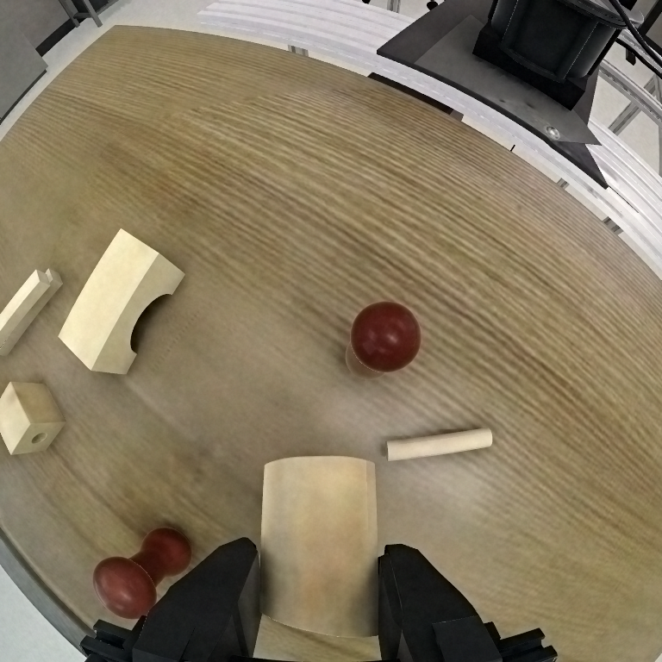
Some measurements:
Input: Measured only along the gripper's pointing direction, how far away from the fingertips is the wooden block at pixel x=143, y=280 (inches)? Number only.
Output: 1.9
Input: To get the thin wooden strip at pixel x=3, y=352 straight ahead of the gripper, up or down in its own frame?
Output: up
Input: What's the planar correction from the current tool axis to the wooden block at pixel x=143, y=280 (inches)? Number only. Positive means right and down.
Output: -3.0, -3.6
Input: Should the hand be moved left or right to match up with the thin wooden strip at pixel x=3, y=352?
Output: left
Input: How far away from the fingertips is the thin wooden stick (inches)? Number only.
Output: 3.2
